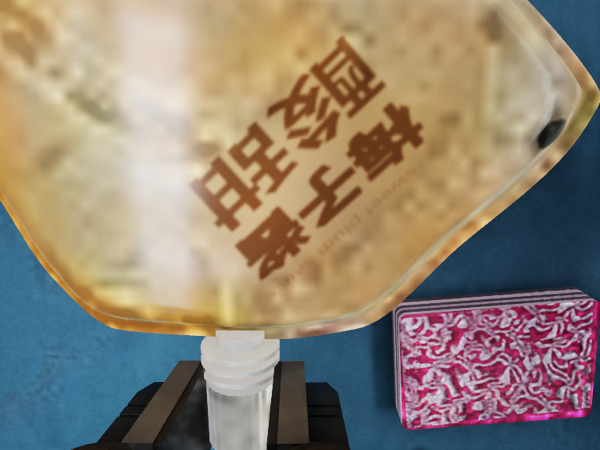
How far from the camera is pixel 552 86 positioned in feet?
0.274

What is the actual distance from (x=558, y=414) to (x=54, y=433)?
0.248m

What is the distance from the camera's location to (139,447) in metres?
0.072

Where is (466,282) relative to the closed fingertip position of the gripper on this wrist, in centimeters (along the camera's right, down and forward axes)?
(9.2, -1.5, 11.7)

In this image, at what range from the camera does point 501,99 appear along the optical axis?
0.084 meters

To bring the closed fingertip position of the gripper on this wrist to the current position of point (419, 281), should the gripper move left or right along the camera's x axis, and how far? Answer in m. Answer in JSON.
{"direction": "right", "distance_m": 0.039}

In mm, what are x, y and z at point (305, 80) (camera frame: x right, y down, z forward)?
(1, -26, 83)

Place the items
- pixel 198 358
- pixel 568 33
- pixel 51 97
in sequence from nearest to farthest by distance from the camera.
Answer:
pixel 51 97 → pixel 568 33 → pixel 198 358

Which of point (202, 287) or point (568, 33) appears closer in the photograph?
point (202, 287)

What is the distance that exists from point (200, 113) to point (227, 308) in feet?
0.124

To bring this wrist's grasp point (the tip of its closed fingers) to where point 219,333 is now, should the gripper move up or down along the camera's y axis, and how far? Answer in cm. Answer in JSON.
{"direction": "up", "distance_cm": 1.8}

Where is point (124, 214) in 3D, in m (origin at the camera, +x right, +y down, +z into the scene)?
(-0.034, -0.002, 0.089)

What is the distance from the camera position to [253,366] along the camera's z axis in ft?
0.325

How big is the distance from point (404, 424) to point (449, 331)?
5.1cm

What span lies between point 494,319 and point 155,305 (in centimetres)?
16.3

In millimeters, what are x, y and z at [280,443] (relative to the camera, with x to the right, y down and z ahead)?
(-3, 34, 72)

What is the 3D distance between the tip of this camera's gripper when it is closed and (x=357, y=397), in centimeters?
14.5

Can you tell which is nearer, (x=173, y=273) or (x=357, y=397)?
(x=173, y=273)

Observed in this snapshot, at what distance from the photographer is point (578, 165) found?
0.206 meters

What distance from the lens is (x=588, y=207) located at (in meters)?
0.211

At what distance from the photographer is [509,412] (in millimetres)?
217

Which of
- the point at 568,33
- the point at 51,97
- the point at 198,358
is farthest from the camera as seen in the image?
the point at 198,358

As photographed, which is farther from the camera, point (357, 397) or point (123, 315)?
point (357, 397)

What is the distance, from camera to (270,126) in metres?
0.085

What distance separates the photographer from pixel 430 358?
0.210 metres

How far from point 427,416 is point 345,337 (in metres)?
0.052
